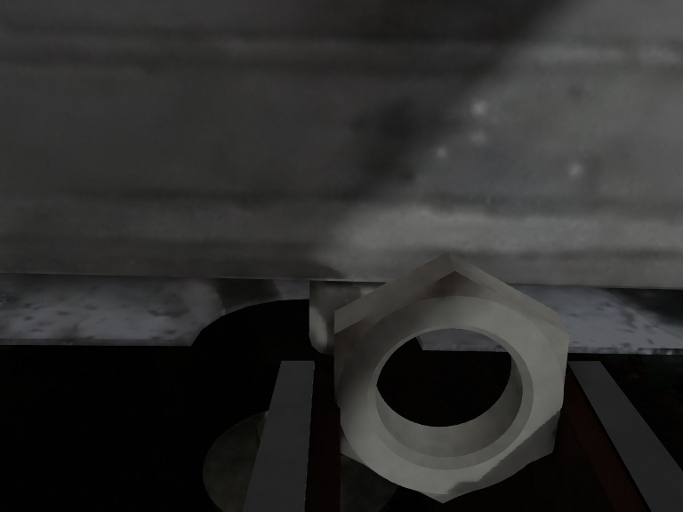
(1) Can you tell if the spot at (252, 337) is closer to the camera than the hexagonal nut at (467, 463)? True or false?
Solution: false
(2) Estimate depth: the spot at (358, 428). Report lengths in cm.
Solution: about 8.4 cm
(3) Given the spot at (204, 496) and the spot at (319, 476), return the one farther from the camera.
Solution: the spot at (204, 496)
(4) How far back from the lens is the spot at (223, 511) (cm)?
Solution: about 19.5 cm
